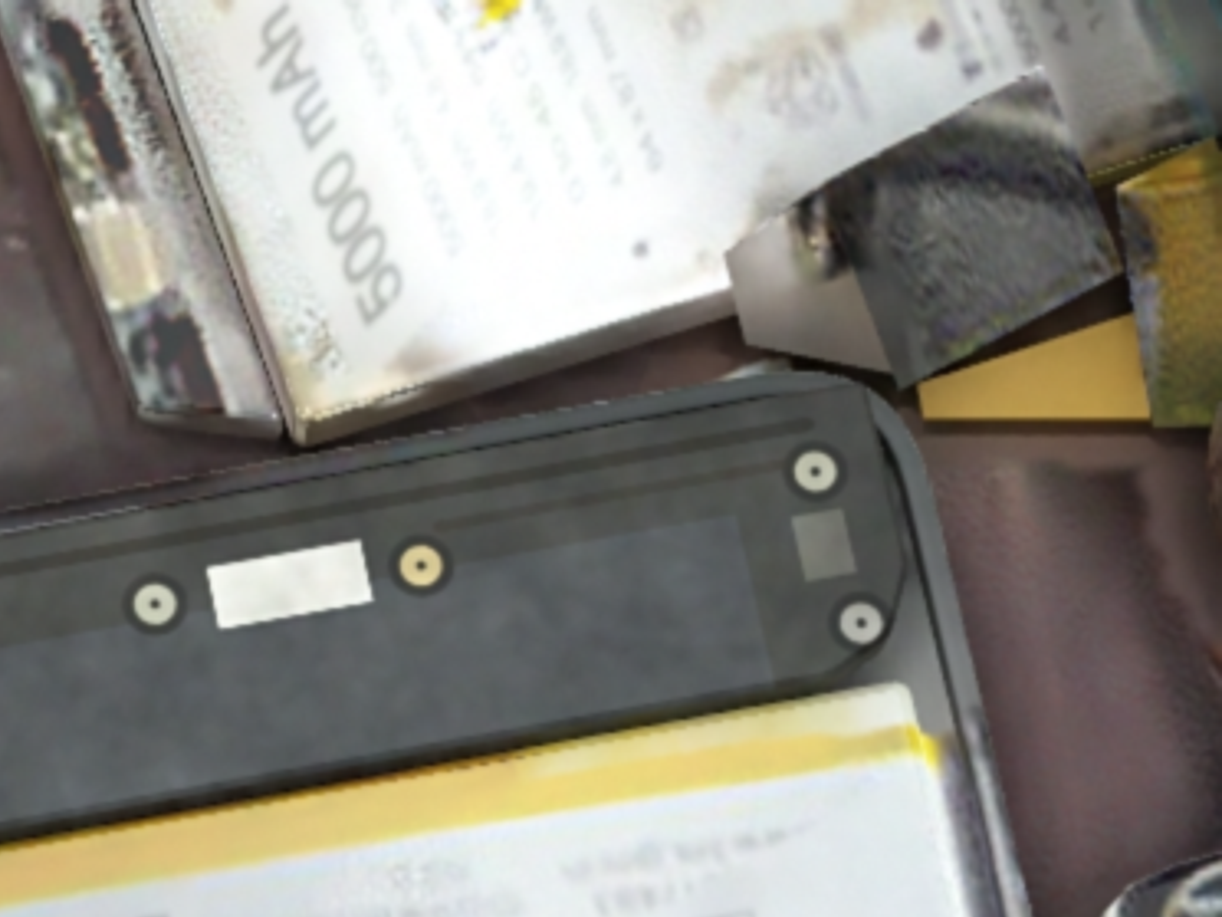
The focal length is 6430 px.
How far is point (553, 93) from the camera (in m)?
0.395
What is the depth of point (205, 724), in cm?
38.0
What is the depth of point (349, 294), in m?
0.392
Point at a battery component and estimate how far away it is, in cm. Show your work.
Pixel: (1016, 241)
Edges: (750, 344), (1083, 167)
Size in the image = √((1083 - 750)² + (344 - 167)²) = 377 px
True size ≈ 2.3 cm
Distance = focal length × true size / size in the image = 6430 × 2.3 / 377 = 39.2 cm
